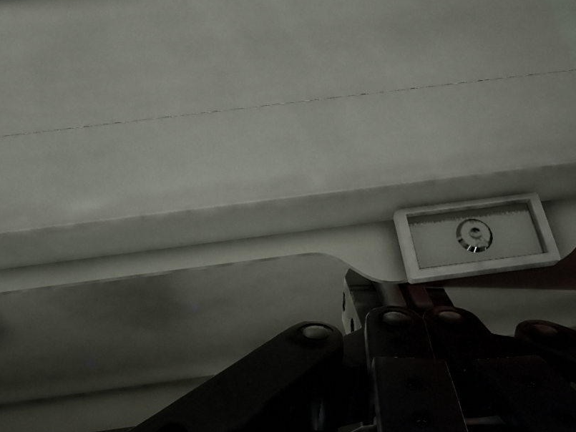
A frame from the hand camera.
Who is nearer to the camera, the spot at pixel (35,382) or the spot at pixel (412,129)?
That's the spot at pixel (412,129).

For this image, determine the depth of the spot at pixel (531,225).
Estimated at 9.1 centimeters.

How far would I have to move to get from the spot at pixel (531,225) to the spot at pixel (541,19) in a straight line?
About 3.6 centimeters apart.

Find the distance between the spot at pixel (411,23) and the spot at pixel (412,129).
The distance is about 2.1 centimeters.

